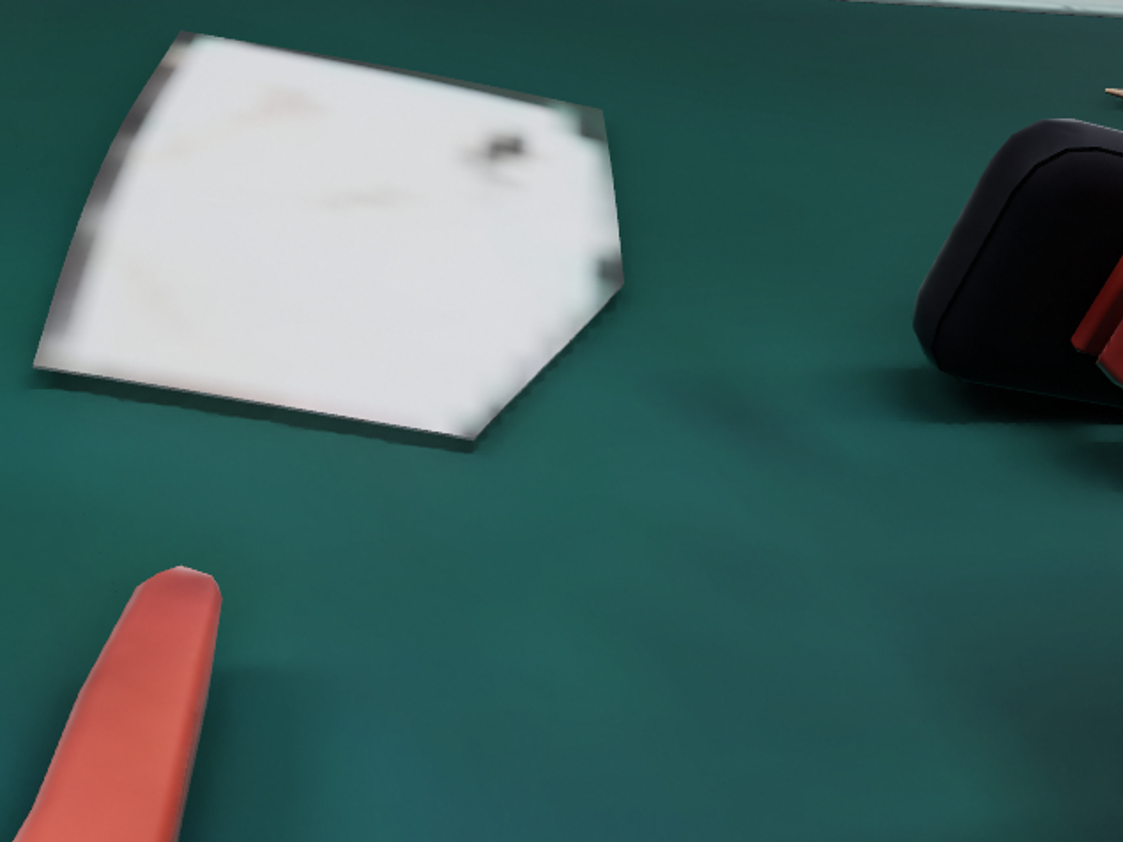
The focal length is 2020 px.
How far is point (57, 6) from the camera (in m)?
0.279
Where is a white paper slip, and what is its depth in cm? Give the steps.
Location: (423, 209)
Opposite edges: (88, 196), (622, 286)
Size in pixels = sqrt((622 - 88)^2 + (286 - 196)^2) = 542 px
Physical size ≈ 6.5 cm
Depth = focal length * physical size / size in pixels = 2020 * 6.5 / 542 = 24.2 cm
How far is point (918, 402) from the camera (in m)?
0.249
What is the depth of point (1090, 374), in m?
0.248
